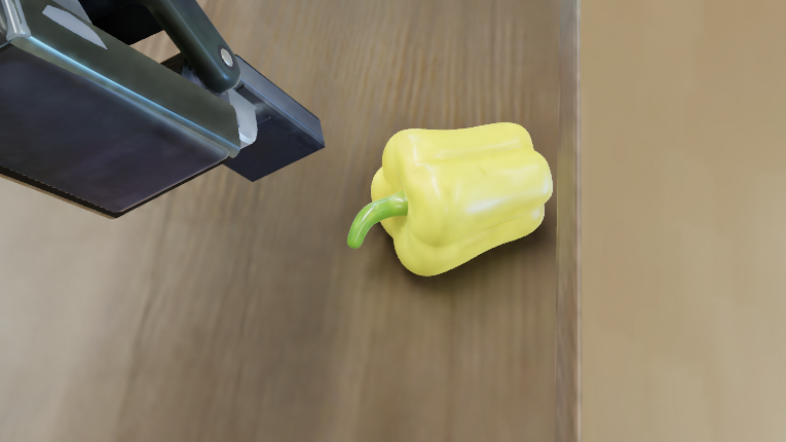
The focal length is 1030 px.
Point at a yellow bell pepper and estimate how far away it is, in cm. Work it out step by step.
Position in the image: (498, 196)
Edges: (365, 206), (551, 193)
Size in pixels = sqrt((551 - 365)^2 + (206 - 193)^2) = 186 px
True size ≈ 6.5 cm
Depth = focal length * true size / size in pixels = 1030 * 6.5 / 186 = 36.0 cm
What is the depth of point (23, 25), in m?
0.15
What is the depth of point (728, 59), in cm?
28.2
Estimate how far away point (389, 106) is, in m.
0.41
